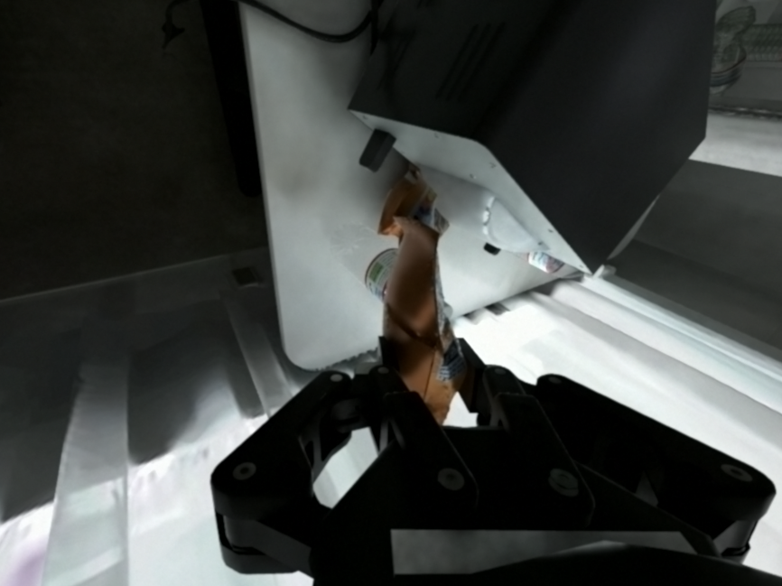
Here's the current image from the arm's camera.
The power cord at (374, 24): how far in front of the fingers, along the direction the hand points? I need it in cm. 20.4
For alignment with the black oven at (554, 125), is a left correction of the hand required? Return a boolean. false
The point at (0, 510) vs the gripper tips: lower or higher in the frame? lower
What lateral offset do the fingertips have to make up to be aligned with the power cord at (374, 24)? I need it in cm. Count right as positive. -1.8
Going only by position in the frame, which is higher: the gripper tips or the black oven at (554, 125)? the black oven at (554, 125)
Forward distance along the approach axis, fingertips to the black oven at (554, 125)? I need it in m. 0.097
